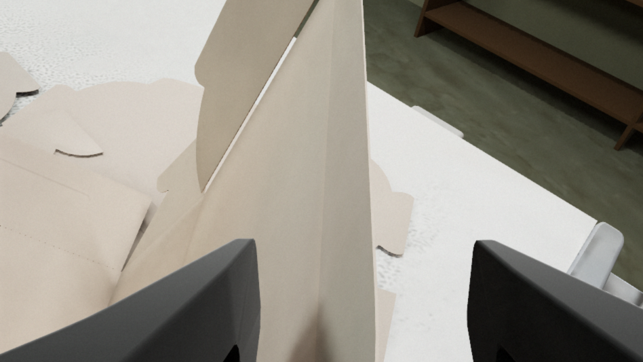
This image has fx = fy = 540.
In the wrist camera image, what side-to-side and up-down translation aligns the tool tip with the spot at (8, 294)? 16.4 centimetres left / 11.9 centimetres down
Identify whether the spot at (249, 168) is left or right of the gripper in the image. left
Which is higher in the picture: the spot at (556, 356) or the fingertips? the fingertips
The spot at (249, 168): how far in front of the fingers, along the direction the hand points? 10.4 centimetres
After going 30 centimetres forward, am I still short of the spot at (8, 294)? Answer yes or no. no
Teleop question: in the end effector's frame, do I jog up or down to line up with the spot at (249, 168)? down
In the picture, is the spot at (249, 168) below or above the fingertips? above
